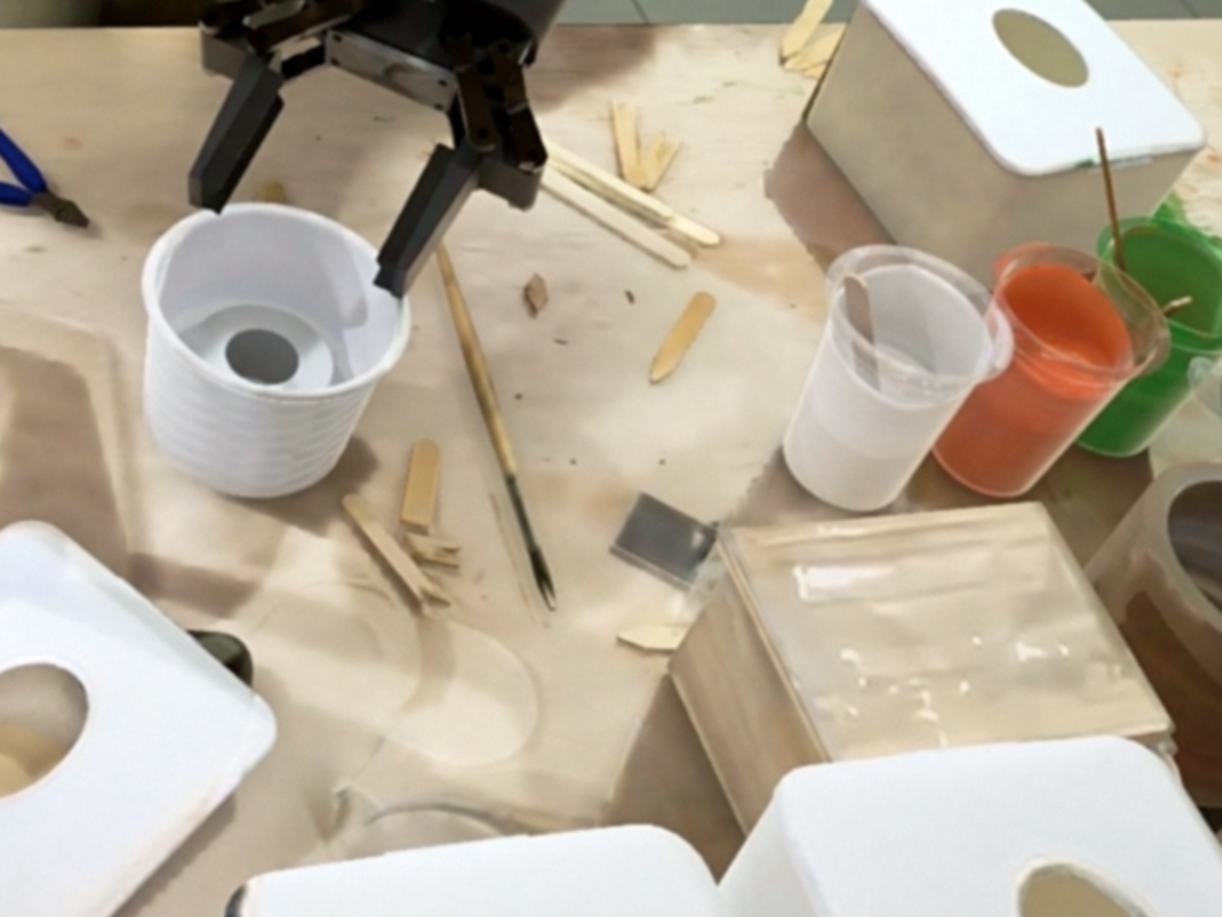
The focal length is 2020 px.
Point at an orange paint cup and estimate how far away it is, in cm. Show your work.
Position in the image: (1047, 378)
Opposite edges: (1019, 493), (1098, 258)
Apparent size = √((1098 − 1019)² + (493 − 258)²) = 248 px
Actual size ≈ 10.0 cm
Depth = focal length × actual size ÷ apparent size = 2020 × 10.0 ÷ 248 = 81.5 cm
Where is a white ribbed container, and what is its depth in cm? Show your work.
Position in the image: (289, 455)
Opposite edges: (276, 203), (276, 496)
Apparent size = 496 − 203 = 293 px
Actual size ≈ 10.8 cm
Depth = focal length × actual size ÷ apparent size = 2020 × 10.8 ÷ 293 = 74.5 cm
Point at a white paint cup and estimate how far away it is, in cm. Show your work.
Position in the image: (927, 362)
Opposite edges: (789, 467), (959, 269)
Apparent size = √((959 − 789)² + (467 − 269)²) = 261 px
Actual size ≈ 10.2 cm
Depth = focal length × actual size ÷ apparent size = 2020 × 10.2 ÷ 261 = 78.9 cm
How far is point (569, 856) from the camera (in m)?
0.468
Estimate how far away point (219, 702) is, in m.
0.643
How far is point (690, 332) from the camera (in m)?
0.849
